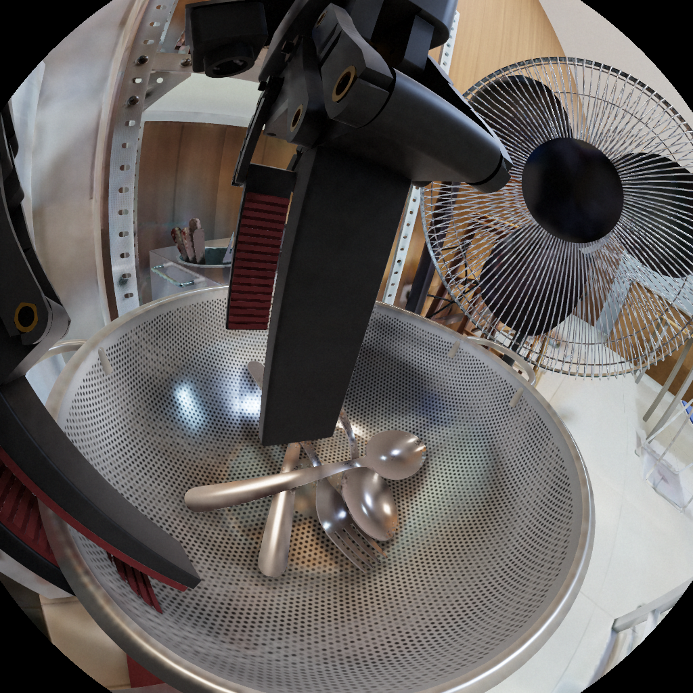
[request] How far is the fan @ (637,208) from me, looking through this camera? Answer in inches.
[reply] About 7.0 in.
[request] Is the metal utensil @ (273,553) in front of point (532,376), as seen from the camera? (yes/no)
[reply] Yes.
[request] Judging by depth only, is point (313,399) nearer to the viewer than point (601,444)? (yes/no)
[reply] Yes.
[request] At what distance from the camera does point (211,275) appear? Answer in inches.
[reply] About 12.2 in.
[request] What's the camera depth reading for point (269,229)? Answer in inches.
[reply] About 5.0 in.
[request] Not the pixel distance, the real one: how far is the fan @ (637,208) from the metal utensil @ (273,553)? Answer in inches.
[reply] About 18.2 in.
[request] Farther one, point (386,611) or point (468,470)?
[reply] Point (468,470).
